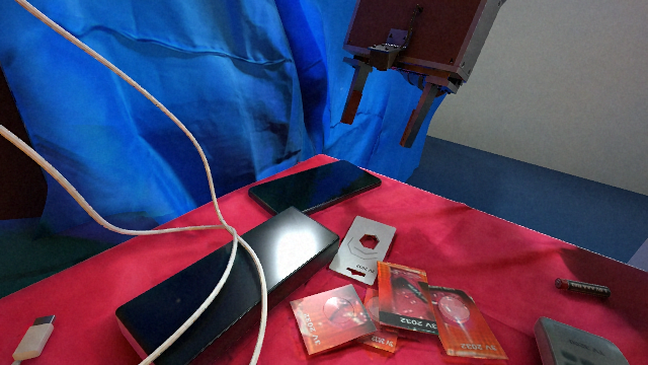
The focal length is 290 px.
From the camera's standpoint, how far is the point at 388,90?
1.05 metres

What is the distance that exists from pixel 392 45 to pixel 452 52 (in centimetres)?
6.7

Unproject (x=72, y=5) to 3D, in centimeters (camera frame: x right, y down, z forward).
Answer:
(-20.0, -14.1, 23.2)

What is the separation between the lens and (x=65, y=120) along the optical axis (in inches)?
9.84

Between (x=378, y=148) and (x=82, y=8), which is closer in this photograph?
(x=82, y=8)

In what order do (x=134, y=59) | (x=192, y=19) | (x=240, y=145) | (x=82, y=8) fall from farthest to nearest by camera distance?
(x=240, y=145) > (x=192, y=19) > (x=134, y=59) > (x=82, y=8)

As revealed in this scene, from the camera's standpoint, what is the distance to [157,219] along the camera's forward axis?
32.8 centimetres

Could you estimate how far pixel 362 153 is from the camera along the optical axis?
3.615ft

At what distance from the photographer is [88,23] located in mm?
243

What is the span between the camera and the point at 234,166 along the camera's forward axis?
0.40 m

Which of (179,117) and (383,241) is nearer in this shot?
(383,241)

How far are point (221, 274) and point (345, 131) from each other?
0.73 meters

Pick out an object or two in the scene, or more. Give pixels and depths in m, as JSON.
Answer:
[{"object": "white cable", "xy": [106, 62], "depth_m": 0.187}, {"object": "red battery pack", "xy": [462, 313], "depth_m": 0.225}, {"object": "black phone", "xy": [337, 188], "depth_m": 0.374}, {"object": "white battery card", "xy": [362, 264], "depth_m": 0.266}]

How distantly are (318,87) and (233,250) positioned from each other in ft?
1.35

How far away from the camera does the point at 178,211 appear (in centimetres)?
34.1

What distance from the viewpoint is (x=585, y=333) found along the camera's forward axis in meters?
0.21

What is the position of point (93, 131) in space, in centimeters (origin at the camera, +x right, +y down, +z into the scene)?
(-20.6, -4.6, 26.1)

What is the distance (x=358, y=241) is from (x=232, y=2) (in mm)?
298
